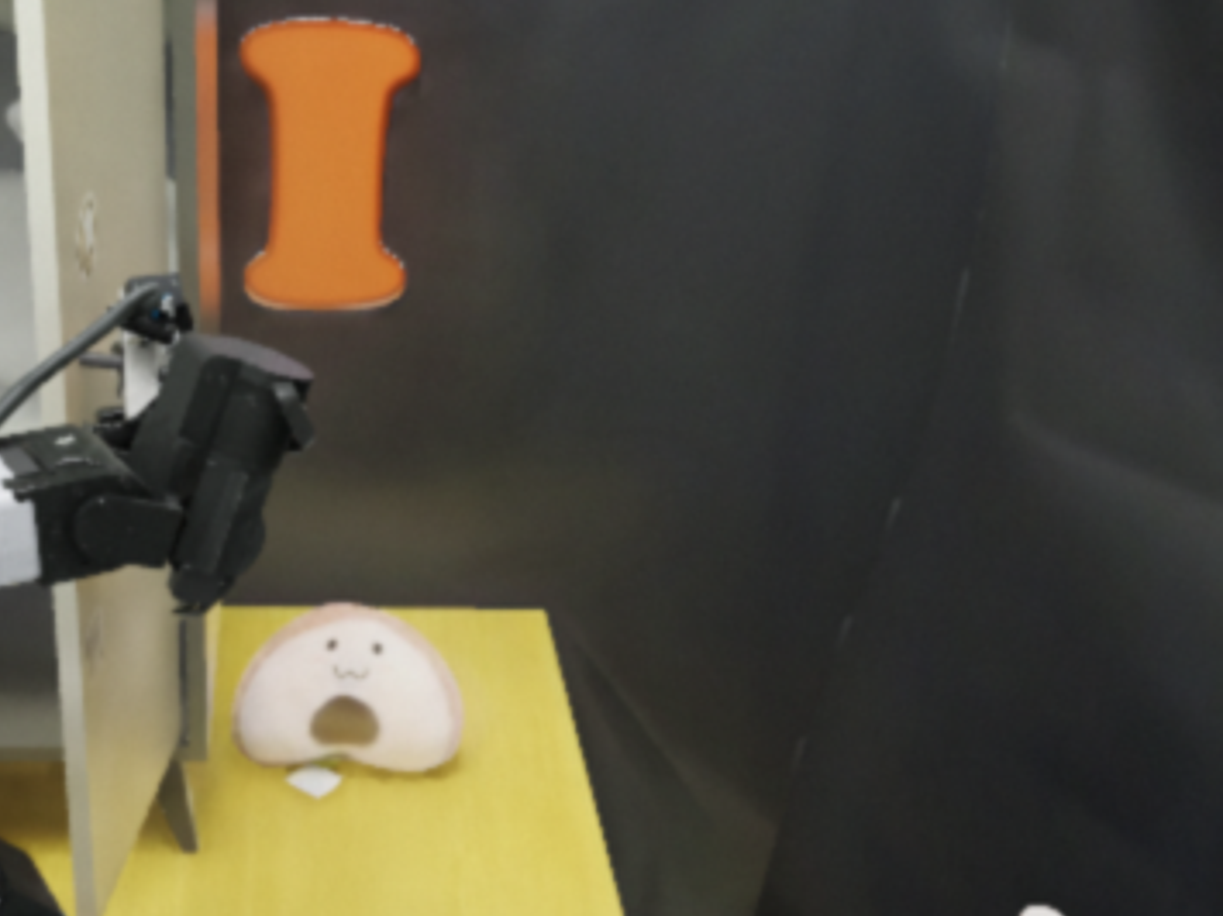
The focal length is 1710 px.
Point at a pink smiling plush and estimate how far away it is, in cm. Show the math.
Pixel: (304, 707)
Opposite edges: (230, 725), (447, 668)
Apparent span = √((447 − 230)² + (725 − 668)²) = 224 px
Actual span ≈ 21.7 cm
Distance = focal length × actual span / apparent span = 1710 × 21.7 / 224 = 165.7 cm
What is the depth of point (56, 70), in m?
0.969
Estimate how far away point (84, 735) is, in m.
1.176
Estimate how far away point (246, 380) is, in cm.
90.0
